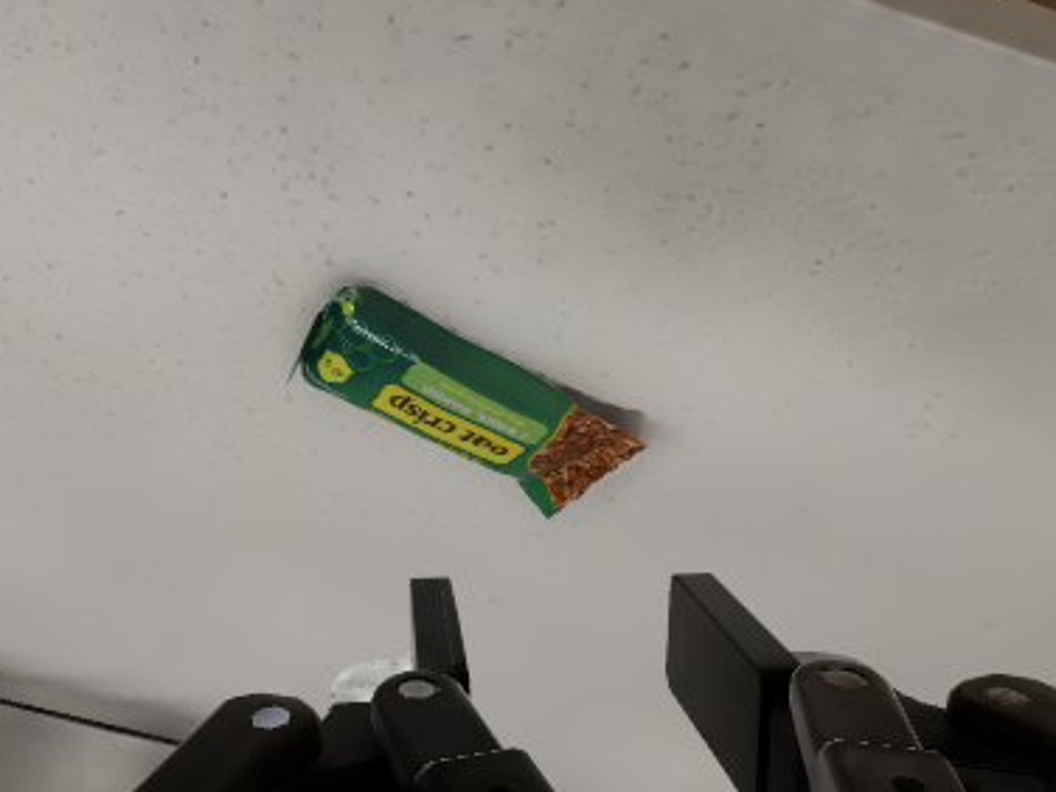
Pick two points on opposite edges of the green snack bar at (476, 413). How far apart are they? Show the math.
True size ≈ 12.8 cm
Opposite edges: (311, 325), (606, 482)
Size in the image = sqrt((606 - 311)^2 + (482 - 325)^2) = 334 px
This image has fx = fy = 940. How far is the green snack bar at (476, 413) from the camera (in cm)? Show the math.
Depth = focal length * true size / size in the image = 940 * 12.8 / 334 = 36.0 cm
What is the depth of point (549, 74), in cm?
26.0
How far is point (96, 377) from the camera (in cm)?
39.1
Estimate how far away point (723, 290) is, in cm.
30.7
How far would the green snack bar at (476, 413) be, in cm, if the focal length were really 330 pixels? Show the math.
Depth = focal length * true size / size in the image = 330 * 12.8 / 334 = 12.6 cm
